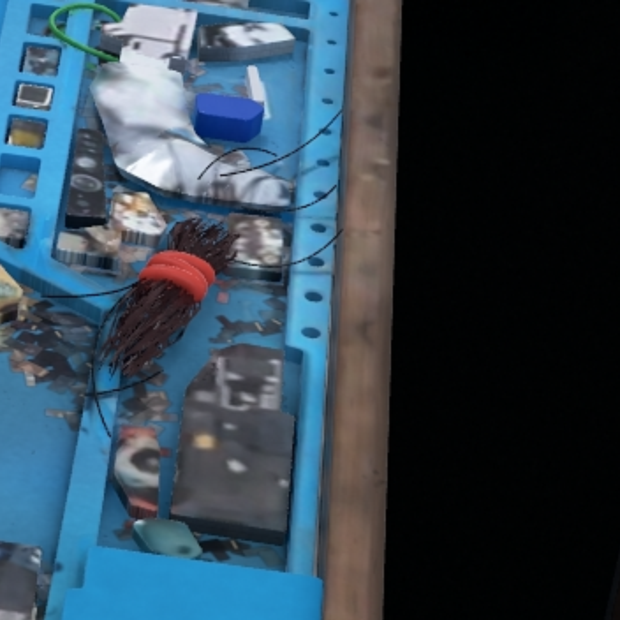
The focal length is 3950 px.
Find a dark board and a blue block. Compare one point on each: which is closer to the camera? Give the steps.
Dark board: at (242, 467), depth ~ 89.1 cm
Blue block: at (224, 108), depth ~ 101.6 cm
Comparison: 89.1 < 101.6
Answer: dark board
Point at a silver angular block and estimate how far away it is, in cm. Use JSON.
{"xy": [231, 46], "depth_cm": 104.9}
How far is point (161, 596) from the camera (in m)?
0.84
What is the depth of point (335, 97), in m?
1.04
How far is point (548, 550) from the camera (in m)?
1.42
